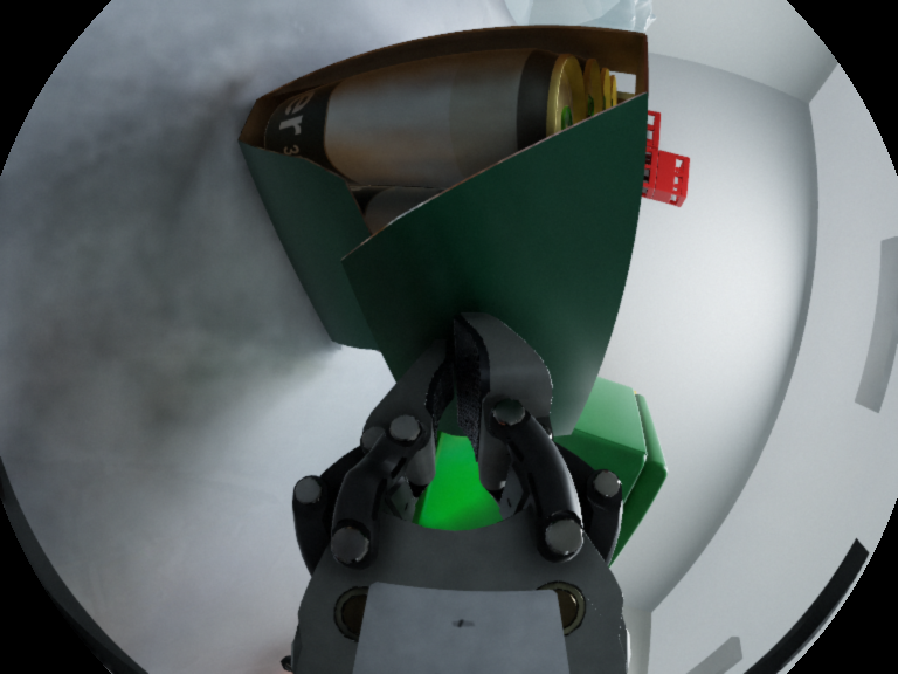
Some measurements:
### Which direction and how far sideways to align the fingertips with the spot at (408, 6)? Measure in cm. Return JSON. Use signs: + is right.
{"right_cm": -3.2}

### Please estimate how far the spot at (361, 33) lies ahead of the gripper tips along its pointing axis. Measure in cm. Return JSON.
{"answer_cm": 16.6}

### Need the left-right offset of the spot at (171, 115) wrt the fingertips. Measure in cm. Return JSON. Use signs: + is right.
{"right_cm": -13.2}

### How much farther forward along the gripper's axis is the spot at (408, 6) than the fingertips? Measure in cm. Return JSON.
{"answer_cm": 21.8}

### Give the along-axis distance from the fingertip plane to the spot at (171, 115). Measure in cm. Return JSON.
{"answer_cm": 4.4}

